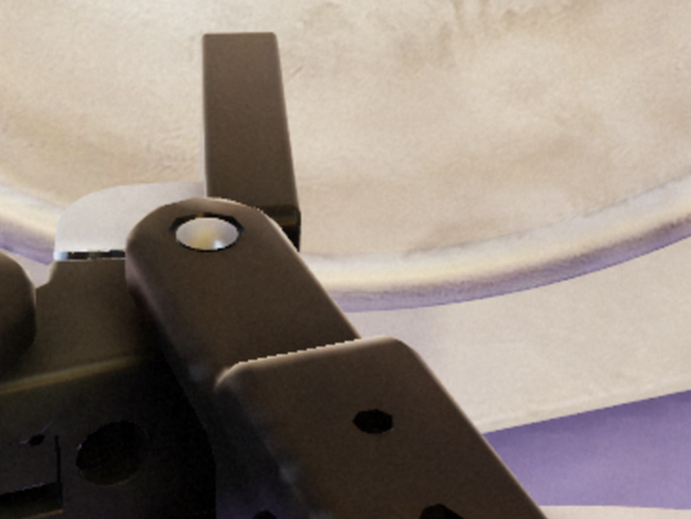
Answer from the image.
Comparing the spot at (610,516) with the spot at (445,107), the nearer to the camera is the spot at (610,516).
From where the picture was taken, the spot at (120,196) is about 5in away.
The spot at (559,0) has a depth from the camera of 10in.
